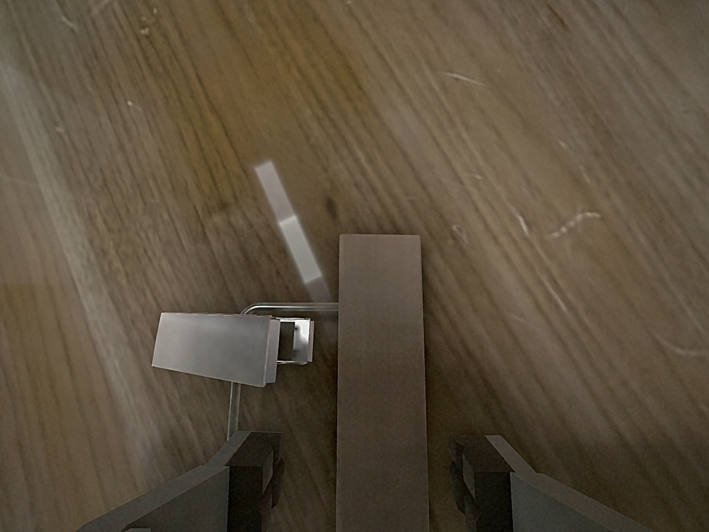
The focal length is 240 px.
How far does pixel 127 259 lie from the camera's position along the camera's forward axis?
0.097 m

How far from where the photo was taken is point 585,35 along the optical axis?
0.324ft

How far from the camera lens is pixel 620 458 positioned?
84 mm

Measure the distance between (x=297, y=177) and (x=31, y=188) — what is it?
112 millimetres

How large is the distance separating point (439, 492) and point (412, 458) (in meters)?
0.026

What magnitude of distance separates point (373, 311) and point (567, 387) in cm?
7.7

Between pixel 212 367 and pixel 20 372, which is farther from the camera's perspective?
pixel 20 372

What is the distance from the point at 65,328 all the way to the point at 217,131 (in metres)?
0.099

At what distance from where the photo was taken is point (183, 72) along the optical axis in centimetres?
10.3

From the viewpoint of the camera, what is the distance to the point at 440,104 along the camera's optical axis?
98 mm

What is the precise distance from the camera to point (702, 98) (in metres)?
0.095

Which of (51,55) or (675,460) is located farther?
(51,55)

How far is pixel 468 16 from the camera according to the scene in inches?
3.99

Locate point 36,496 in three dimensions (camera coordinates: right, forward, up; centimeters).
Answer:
(-11.8, 9.0, -8.6)

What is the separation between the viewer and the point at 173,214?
0.098 meters

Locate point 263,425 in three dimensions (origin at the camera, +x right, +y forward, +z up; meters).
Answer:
(-0.034, 0.089, -0.059)
